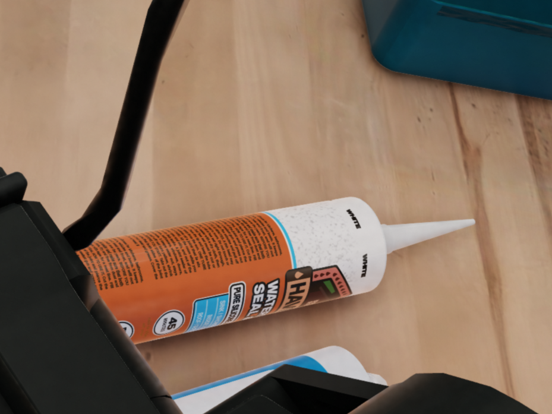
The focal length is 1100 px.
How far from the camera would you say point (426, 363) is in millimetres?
554

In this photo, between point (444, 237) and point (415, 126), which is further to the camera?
point (415, 126)

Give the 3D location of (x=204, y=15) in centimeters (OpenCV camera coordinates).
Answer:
(-4.1, -11.0, 63.4)

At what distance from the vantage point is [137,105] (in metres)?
0.19

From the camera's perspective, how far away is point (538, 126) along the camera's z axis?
0.69 m

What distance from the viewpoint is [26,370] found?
192mm

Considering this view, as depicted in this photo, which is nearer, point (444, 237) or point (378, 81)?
point (444, 237)

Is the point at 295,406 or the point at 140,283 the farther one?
the point at 140,283

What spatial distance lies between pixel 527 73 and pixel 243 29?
17.7cm

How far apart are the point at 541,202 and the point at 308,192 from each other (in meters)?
0.15

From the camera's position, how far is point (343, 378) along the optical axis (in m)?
0.20

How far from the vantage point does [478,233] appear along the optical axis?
0.62 m

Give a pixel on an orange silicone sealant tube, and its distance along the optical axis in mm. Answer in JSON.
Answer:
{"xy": [267, 250], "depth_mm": 496}

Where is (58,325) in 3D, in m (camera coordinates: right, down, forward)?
(-0.039, 0.021, 0.199)

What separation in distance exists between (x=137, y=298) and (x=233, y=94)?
180 mm

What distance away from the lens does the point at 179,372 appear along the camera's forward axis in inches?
19.72

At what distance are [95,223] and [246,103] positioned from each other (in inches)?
15.68

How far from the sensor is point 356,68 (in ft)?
2.15
